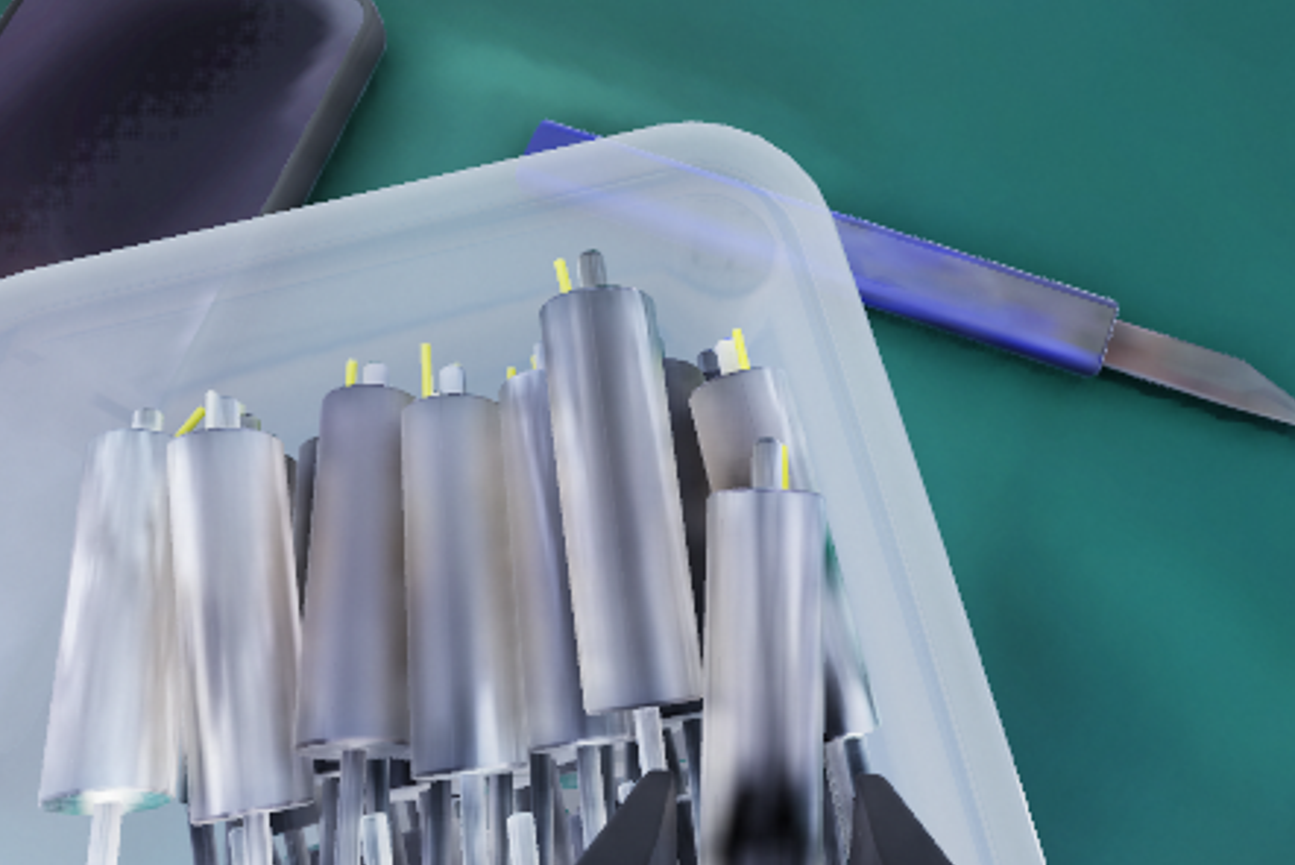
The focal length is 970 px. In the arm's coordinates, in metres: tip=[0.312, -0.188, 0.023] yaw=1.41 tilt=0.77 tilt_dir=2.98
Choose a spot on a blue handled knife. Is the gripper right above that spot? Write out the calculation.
Blue handled knife: at (871, 250)
Spot straight below the gripper: (763, 812)
Error right in the picture ≈ 0.022 m
Error up in the picture ≈ 0.108 m
Picture right, in the arm's axes = (cos(yaw), sin(yaw)) = (cos(1.41), sin(1.41)) = (0.160, 0.987)
Picture up, in the arm's axes = (-sin(yaw), cos(yaw)) = (-0.987, 0.160)
Move = error right × picture right + error up × picture up = 0.022 × (0.160, 0.987) + 0.108 × (-0.987, 0.160) = (-0.103, 0.039) m
Target = tip + move = (0.312, -0.188) + (-0.103, 0.039) = (0.209, -0.149) m
Length of the move = √((-0.103)² + 0.039²) = 0.110 m
Lined up (within 0.02 m)? 0.110 ≥ 0.02, so no
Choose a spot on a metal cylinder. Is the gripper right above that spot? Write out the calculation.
Metal cylinder: at (772, 623)
Spot straight below the gripper: (763, 812)
Error right in the picture ≈ 0.001 m
Error up in the picture ≈ 0.020 m
Picture right, in the arm's axes = (cos(yaw), sin(yaw)) = (cos(1.41), sin(1.41)) = (0.160, 0.987)
Picture up, in the arm's axes = (-sin(yaw), cos(yaw)) = (-0.987, 0.160)
Move = error right × picture right + error up × picture up = 0.001 × (0.160, 0.987) + 0.020 × (-0.987, 0.160) = (-0.020, 0.004) m
Target = tip + move = (0.312, -0.188) + (-0.020, 0.004) = (0.292, -0.184) m
Length of the move = √((-0.020)² + 0.004²) = 0.02040 m
Lined up (within 0.02 m)? 0.02040 ≥ 0.02, so no
